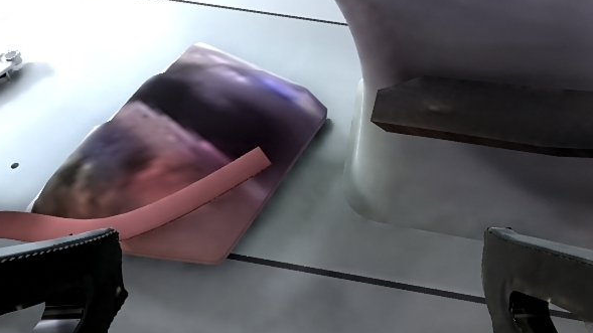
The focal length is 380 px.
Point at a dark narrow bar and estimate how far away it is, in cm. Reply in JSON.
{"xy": [584, 127], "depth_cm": 9.7}
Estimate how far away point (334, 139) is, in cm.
21.5
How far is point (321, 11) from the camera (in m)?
0.286
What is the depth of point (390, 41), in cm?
10.6
